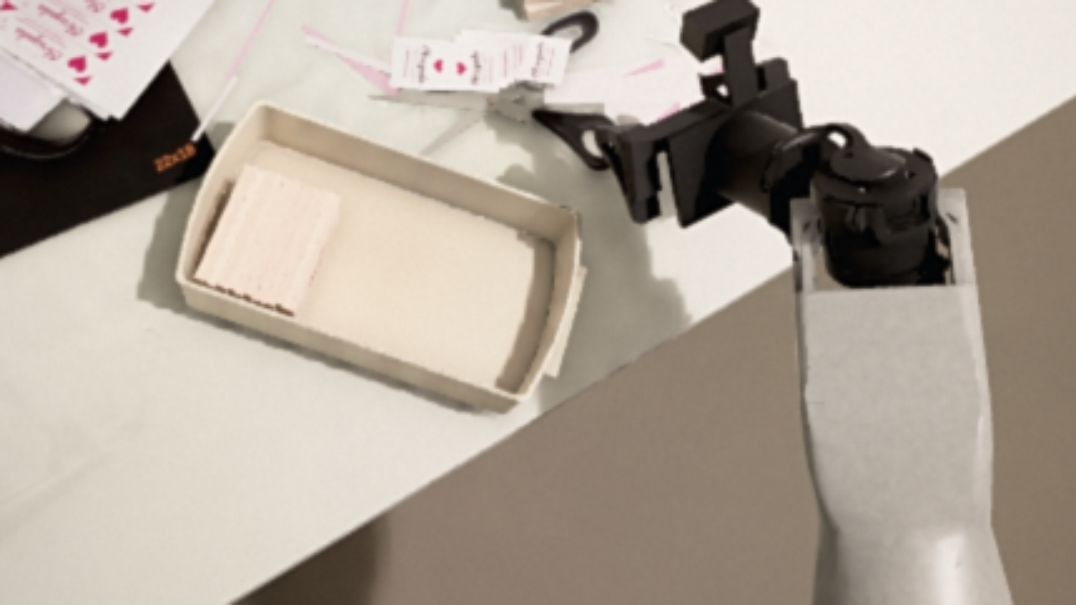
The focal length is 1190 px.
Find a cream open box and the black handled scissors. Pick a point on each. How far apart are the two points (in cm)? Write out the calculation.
Cream open box: at (502, 282), depth ≈ 87.0 cm
Black handled scissors: at (568, 126), depth ≈ 92.8 cm
Difference in the image plane ≈ 12.6 cm
Depth difference = 92.8 − 87.0 = 5.8 cm
Total distance = √(difference in the image plane² + depth difference²) = √(12.6² + 5.8²) = 13.9 cm
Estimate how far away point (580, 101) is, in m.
0.949
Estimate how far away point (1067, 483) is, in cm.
170.6
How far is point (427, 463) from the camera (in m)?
0.815
